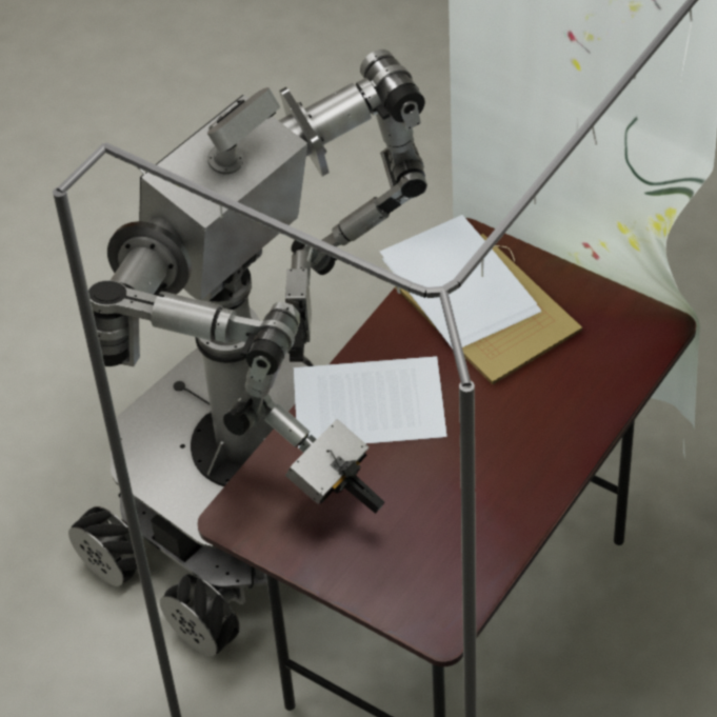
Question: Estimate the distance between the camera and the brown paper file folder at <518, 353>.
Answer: It's 4.33 m away.

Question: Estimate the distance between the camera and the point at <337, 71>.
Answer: It's 6.01 m away.

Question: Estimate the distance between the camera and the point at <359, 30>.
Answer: It's 6.12 m away.

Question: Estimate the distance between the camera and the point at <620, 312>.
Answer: It's 4.41 m away.

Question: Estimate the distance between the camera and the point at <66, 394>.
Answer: It's 5.30 m away.

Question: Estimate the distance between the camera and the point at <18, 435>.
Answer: It's 5.22 m away.

